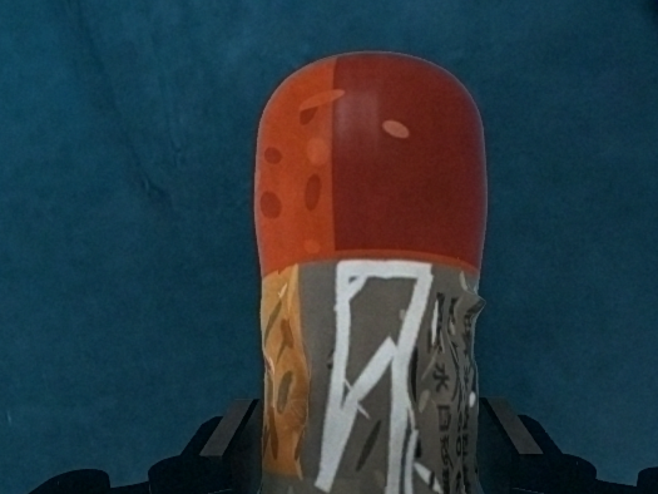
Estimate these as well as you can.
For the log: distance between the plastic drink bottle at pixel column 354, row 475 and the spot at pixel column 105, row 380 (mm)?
248 millimetres
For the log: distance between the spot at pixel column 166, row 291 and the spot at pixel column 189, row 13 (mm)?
135 millimetres
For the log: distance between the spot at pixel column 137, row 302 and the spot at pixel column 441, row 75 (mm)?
226 millimetres
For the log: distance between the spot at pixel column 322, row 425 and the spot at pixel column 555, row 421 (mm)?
166 millimetres
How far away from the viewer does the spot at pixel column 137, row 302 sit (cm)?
30.8 centimetres
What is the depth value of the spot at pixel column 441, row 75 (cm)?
13.6 centimetres
